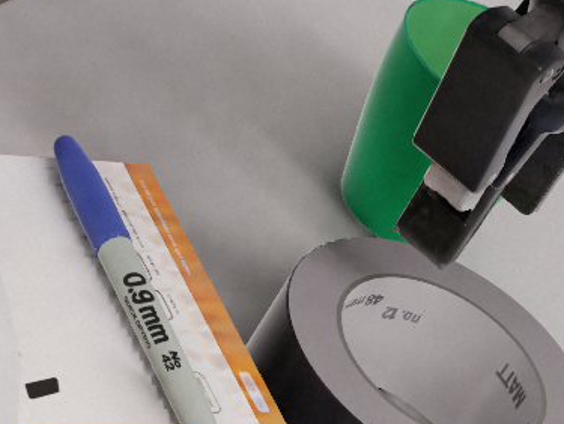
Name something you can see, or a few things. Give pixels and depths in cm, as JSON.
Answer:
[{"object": "pen", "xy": [160, 355], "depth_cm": 76.9}]

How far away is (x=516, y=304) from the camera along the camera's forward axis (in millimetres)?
881

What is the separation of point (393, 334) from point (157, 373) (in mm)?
135

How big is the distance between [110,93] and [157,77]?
3.0cm

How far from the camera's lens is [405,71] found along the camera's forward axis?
927mm

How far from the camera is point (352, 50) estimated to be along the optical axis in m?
1.07

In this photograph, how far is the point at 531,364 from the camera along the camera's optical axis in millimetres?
857

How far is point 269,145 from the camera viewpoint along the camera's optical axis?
3.222 feet

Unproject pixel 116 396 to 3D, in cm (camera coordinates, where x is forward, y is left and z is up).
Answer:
(75.9, 5.1, -5.6)

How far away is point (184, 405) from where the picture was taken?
29.82 inches

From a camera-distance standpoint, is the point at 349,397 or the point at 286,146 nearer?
the point at 349,397

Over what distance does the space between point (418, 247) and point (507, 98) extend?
0.09m

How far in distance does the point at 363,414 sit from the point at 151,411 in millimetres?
73

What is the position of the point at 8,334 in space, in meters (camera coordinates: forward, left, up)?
(0.376, 0.041, -0.019)

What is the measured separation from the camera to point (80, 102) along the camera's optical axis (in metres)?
0.94

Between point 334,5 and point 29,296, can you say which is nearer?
point 29,296

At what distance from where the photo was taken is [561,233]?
3.390ft

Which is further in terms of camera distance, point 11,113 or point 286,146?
point 286,146
